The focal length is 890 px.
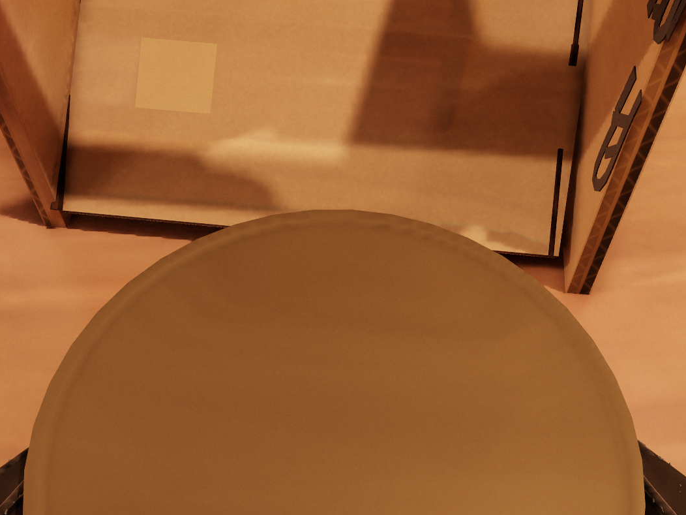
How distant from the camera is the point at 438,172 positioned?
231mm

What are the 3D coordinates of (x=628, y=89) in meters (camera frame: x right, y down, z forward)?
(0.060, -0.035, 0.184)

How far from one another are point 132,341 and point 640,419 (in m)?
0.147

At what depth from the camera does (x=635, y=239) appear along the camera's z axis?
0.797 feet

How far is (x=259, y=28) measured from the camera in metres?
0.238

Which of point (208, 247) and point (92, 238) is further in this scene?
point (92, 238)

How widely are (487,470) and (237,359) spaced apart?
3.2 cm

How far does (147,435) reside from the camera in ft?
0.325

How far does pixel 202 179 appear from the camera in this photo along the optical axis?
0.771ft

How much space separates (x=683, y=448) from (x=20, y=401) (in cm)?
15.9

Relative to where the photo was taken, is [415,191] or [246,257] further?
[415,191]

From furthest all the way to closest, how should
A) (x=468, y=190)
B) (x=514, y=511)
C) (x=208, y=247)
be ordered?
(x=468, y=190), (x=208, y=247), (x=514, y=511)

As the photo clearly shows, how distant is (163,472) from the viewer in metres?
0.096

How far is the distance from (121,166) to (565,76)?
0.120 metres

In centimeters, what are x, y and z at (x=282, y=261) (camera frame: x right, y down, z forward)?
(-0.8, 0.0, 11.4)

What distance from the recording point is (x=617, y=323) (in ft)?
0.748

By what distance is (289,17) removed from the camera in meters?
0.238

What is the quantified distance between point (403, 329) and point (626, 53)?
11.2cm

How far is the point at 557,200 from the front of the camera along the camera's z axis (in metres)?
0.228

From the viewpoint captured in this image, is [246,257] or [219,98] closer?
[246,257]

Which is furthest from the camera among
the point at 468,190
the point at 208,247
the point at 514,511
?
the point at 468,190

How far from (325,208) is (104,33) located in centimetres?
7.7

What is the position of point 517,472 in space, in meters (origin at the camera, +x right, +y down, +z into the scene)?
(0.019, 0.024, 0.097)
